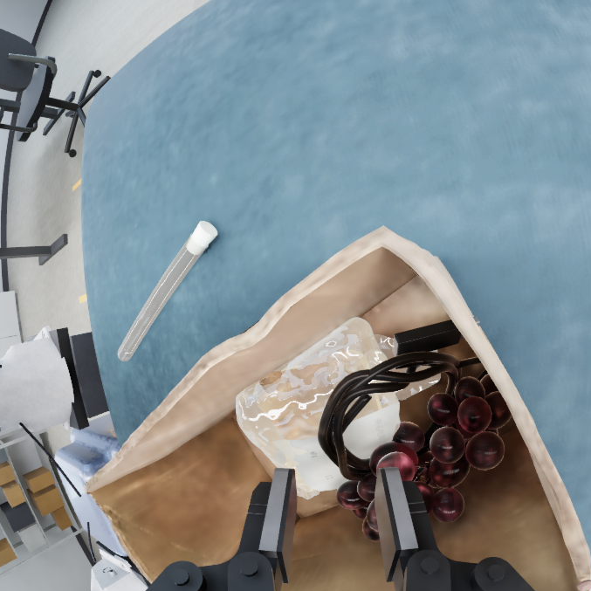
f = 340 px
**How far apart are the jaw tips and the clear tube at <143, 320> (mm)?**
289mm

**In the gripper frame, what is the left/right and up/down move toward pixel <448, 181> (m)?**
0.08m right, 0.11m up

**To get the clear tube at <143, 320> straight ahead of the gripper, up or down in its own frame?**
down

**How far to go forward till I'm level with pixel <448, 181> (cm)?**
14cm

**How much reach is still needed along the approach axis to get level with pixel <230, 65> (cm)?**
25cm

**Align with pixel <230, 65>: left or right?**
left

